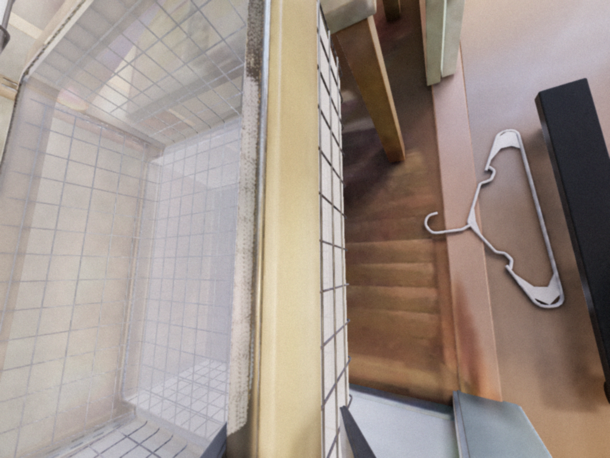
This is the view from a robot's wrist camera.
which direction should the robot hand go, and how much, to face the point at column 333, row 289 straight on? 1.1 inches to the right and 1.6 inches up, then it's aligned.
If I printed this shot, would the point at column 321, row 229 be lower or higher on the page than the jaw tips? The point at column 321, row 229 is higher in the shot.
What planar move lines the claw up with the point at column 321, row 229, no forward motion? 0.6 inches to the right and 3.4 inches up in the gripper's frame.
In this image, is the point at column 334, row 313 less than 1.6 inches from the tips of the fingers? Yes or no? No
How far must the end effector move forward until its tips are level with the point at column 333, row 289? Approximately 3.5 inches.
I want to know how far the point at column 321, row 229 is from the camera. Its depth is about 6.6 inches.
